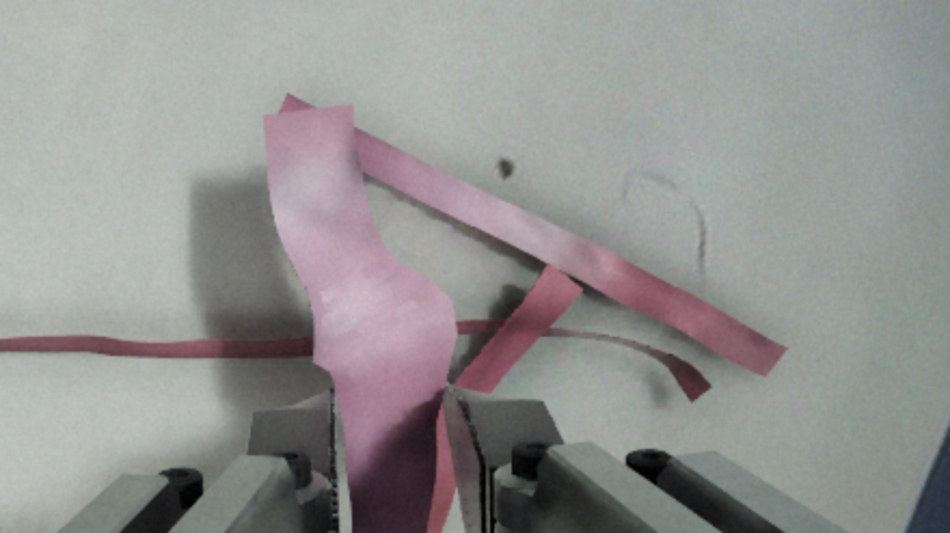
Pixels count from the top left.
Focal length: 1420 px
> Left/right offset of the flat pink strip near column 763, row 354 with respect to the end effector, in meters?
0.074 meters right
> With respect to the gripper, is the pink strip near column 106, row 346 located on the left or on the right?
left
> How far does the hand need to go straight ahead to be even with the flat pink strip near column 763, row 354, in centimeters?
about 3.8 centimeters
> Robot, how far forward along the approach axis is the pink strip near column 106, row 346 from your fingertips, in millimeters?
about 37 millimeters
